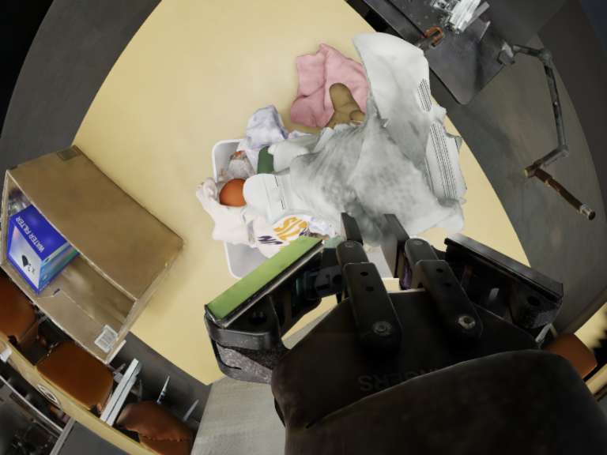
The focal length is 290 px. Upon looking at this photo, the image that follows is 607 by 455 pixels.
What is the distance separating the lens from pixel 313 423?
5.2cm

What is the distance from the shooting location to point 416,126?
7.14 inches

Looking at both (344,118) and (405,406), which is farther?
(344,118)

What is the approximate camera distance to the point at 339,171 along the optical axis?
16.9 centimetres

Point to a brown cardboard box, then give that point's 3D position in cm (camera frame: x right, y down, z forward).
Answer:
[72,198], at (-54.9, -6.8, 53.5)

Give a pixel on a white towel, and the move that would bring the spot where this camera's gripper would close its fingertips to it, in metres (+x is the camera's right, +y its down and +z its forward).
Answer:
[409,167], offset (0.019, -0.032, -0.026)

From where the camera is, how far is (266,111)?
481 millimetres

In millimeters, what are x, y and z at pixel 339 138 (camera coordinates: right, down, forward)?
(23, -58, 182)

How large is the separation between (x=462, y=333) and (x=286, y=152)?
0.780ft

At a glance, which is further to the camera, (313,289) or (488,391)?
(313,289)

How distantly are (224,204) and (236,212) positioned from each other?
0.03 meters

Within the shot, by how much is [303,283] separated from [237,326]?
46 mm

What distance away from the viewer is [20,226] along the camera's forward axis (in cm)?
49.4

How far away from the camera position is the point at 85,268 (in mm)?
791

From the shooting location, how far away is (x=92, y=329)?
671mm

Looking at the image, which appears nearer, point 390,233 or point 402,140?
point 390,233

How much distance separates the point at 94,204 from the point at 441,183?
72.4 centimetres

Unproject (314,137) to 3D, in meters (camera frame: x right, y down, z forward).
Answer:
(0.015, -0.117, 0.365)

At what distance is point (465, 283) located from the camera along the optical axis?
125mm
